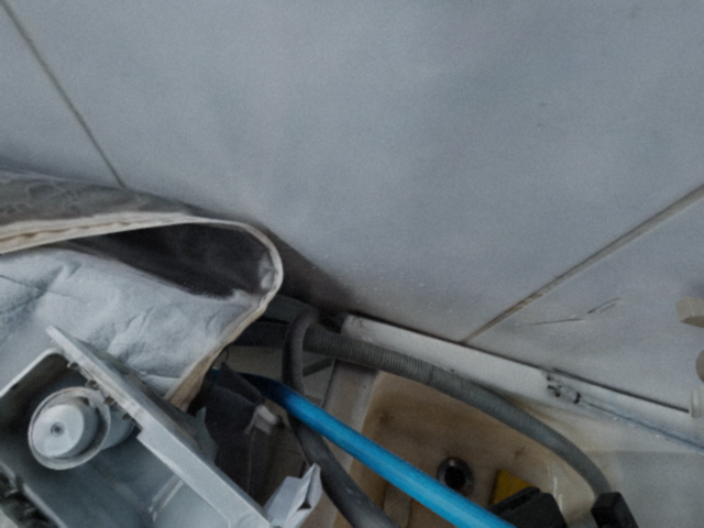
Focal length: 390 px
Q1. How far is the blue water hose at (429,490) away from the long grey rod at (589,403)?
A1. approx. 33.4 centimetres

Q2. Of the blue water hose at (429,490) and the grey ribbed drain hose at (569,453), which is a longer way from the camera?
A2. the grey ribbed drain hose

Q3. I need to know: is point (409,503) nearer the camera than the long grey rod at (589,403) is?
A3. no

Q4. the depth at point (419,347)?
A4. approx. 45.9 centimetres

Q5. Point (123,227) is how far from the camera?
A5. approx. 26.2 centimetres

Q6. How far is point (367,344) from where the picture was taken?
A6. approx. 41.8 centimetres

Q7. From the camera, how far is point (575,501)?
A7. approx. 64.4 centimetres

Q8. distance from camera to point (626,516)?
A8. approx. 39.5 centimetres

